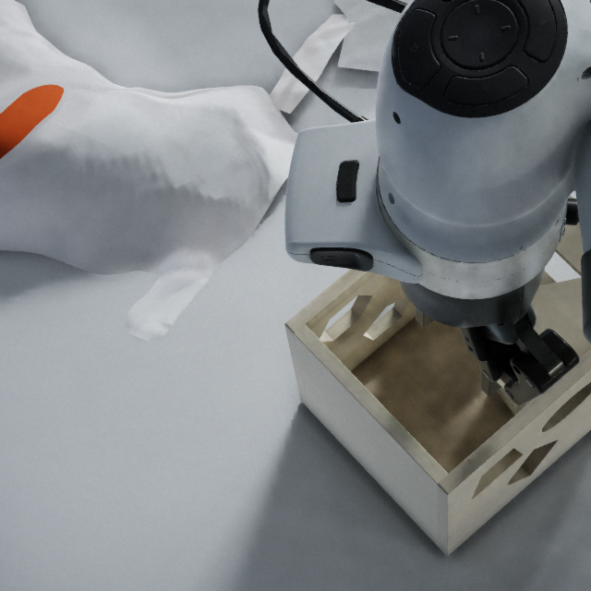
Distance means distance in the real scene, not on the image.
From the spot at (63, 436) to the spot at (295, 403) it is 0.5 feet.
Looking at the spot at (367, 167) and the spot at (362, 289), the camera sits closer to the spot at (367, 167).
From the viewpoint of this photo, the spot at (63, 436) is 4.2 feet away.
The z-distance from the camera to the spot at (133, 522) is 4.1 feet.
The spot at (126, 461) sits 4.2 feet from the camera.
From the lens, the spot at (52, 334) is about 4.3 feet away.
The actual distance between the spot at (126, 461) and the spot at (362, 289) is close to 0.7 feet.
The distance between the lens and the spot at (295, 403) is 4.2 feet.
